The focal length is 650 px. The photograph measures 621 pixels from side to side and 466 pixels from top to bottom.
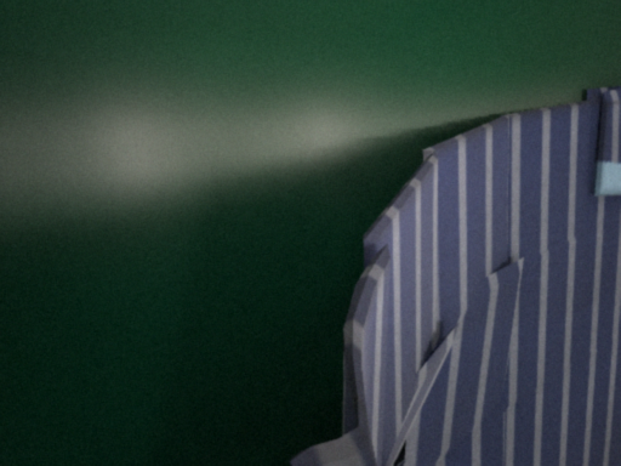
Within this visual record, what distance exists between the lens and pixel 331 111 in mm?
232

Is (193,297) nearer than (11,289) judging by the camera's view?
No

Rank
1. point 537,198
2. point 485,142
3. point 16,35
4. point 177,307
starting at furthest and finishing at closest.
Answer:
point 537,198
point 485,142
point 177,307
point 16,35

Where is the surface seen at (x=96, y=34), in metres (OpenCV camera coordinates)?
(-0.058, -0.054, 0.176)

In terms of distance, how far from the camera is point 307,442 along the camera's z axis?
0.818ft

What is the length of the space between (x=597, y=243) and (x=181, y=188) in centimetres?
25.5

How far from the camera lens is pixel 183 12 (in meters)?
0.19

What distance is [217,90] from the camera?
202 mm

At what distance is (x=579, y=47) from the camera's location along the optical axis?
0.33 meters

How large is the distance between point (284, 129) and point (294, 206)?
1.07 inches

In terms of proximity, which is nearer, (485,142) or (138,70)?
(138,70)

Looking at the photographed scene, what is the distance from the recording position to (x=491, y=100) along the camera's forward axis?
0.948 feet

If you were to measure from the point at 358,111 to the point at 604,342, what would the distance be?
0.782 feet

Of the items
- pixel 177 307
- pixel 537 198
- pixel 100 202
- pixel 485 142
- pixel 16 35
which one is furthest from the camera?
pixel 537 198

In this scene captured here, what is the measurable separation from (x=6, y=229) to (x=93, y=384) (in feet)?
0.17

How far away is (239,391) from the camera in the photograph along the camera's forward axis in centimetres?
22.5

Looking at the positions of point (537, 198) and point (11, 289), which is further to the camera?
point (537, 198)

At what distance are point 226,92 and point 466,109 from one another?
0.12 m

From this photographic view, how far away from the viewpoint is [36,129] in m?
0.17

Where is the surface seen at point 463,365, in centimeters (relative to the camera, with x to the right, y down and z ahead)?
(6.7, 5.8, 28.3)

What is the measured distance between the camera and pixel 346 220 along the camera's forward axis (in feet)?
0.80

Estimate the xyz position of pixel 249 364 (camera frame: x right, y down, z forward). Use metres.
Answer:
(-0.021, 0.046, 0.226)
